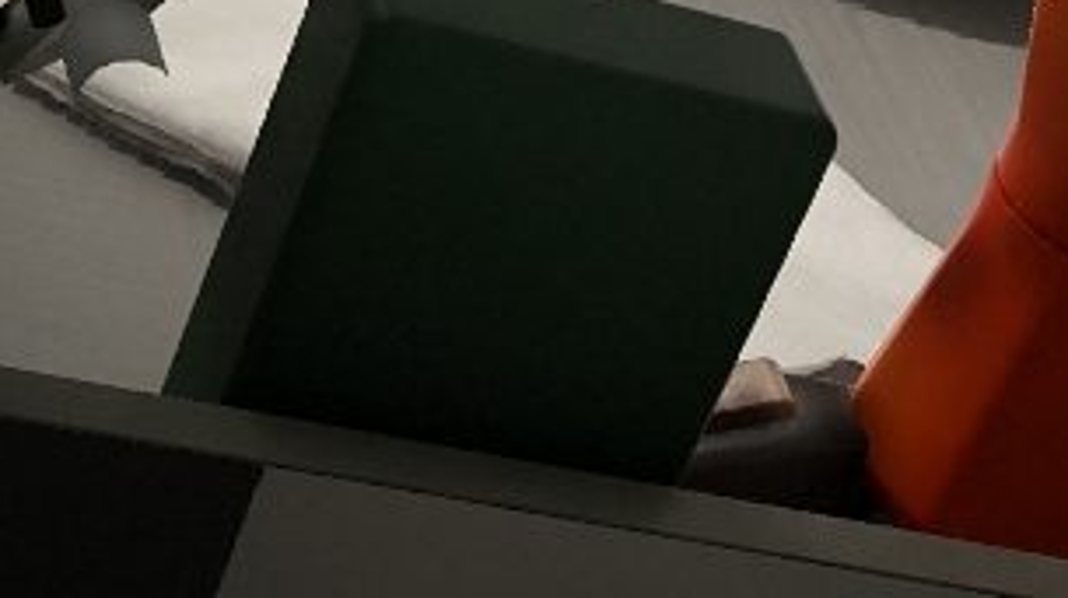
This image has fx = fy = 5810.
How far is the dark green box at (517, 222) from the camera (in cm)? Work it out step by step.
Actual size ~ 10.4 cm
Opposite edges: (249, 156), (771, 286)
Size in the image = sqrt((771 - 249)**2 + (286 - 156)**2) = 538 px
Distance from the camera = focal length * actual size / size in the image = 5810 * 10.4 / 538 = 112.3 cm
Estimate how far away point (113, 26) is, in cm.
106.3
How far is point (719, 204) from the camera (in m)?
1.12
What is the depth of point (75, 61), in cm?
106.0
